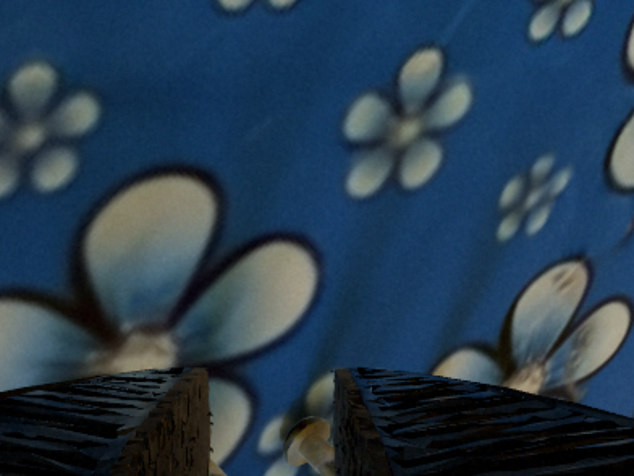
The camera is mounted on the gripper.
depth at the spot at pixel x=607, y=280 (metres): 0.263
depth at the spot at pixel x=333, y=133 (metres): 0.185
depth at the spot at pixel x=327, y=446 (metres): 0.215
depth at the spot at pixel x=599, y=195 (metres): 0.242
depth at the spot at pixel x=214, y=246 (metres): 0.182
